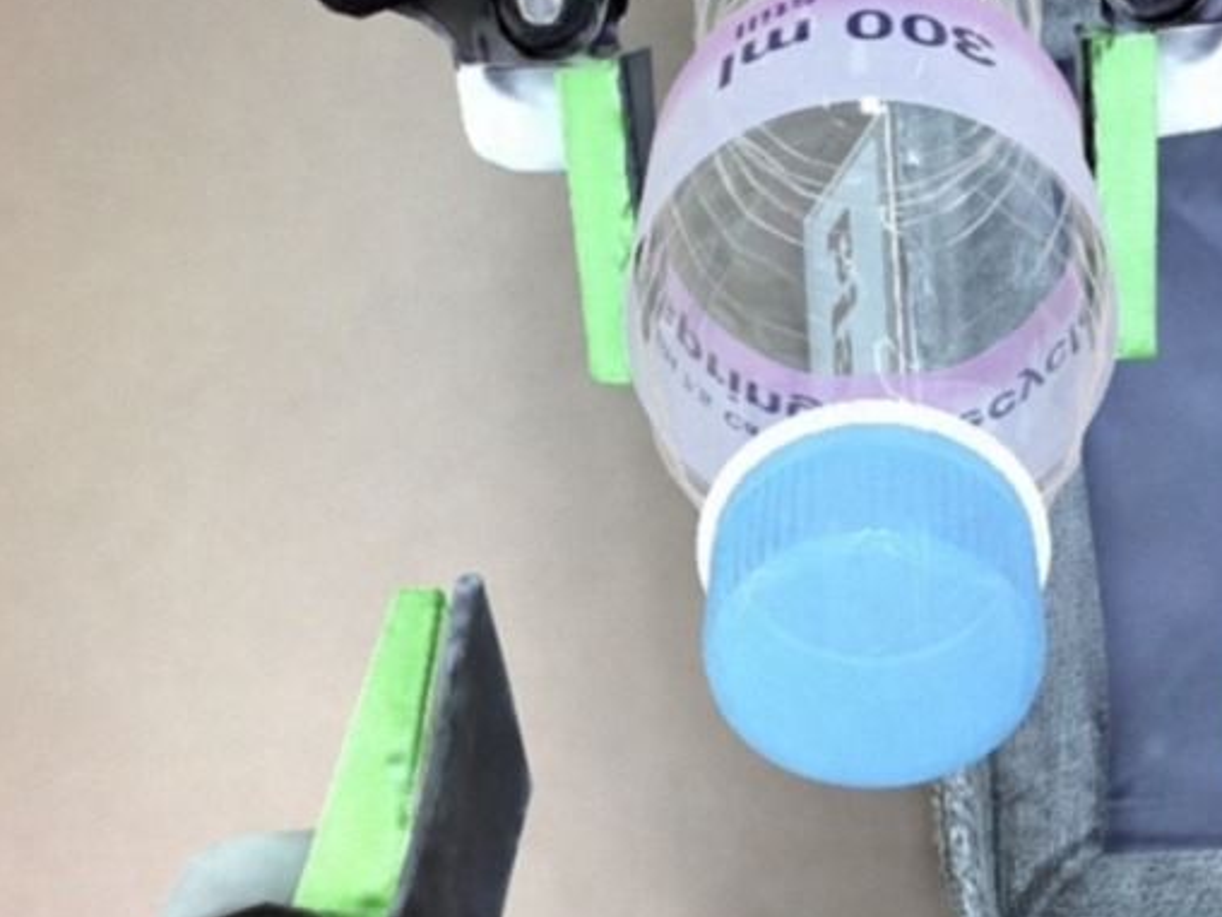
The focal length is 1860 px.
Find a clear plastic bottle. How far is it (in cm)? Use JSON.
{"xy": [910, 246], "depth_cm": 17.5}
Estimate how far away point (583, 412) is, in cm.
50.1
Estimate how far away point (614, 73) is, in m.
0.205
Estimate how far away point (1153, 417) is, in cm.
48.9
